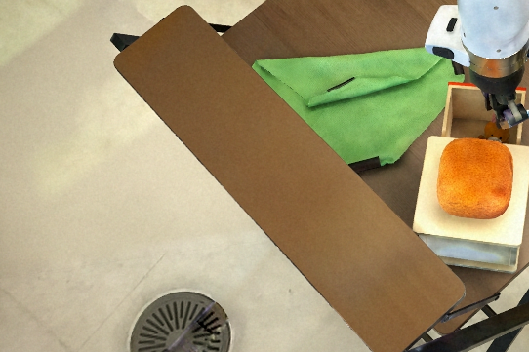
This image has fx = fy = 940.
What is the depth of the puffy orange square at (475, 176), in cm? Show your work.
Actual size ≈ 10.5 cm
Opposite edges: (470, 218), (480, 139)
Apparent size = sqrt((480 - 470)^2 + (218 - 139)^2) = 80 px
Distance = focal length * actual size / apparent size = 940 * 10.5 / 80 = 123.4 cm
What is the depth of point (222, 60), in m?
1.39
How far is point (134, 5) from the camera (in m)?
2.46
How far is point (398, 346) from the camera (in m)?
1.21
